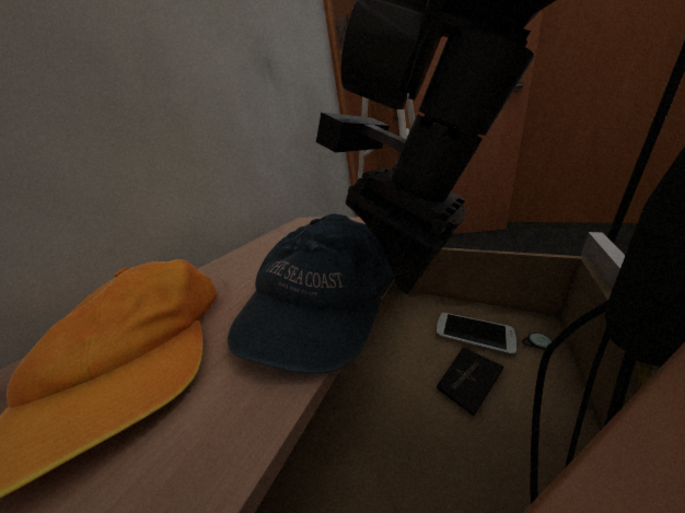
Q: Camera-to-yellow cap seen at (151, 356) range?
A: 0.220 m.
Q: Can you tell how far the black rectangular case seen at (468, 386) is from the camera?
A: 0.325 m.
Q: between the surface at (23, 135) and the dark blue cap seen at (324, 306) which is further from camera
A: The surface at (23, 135).
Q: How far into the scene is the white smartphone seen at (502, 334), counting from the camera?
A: 0.393 m.
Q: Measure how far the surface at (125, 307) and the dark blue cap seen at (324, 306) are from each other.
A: 0.198 m.
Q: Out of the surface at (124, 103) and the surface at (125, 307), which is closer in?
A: The surface at (125, 307).
